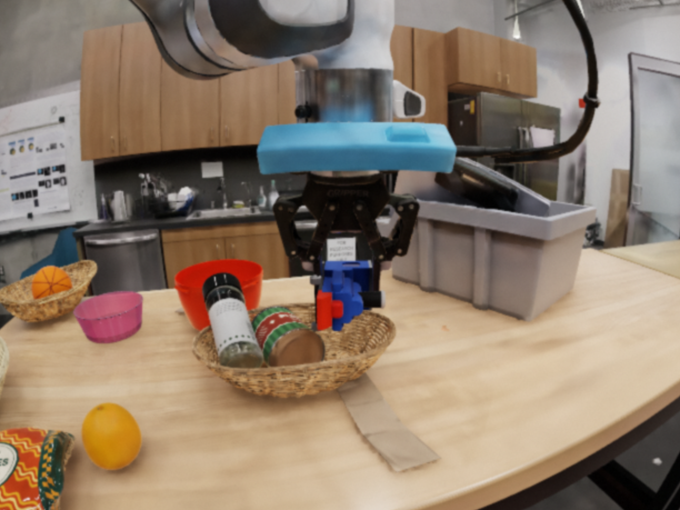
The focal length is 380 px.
By my estimate, the spice bottle at <231, 337> is 38 cm from the camera.
The point at <211, 293> and the brown oval basket at <332, 371> are 17 cm apart.
By my estimate, the point at <195, 509> is 23 cm from the camera.
The scene depth at the brown oval basket at <332, 371> is 35 cm.
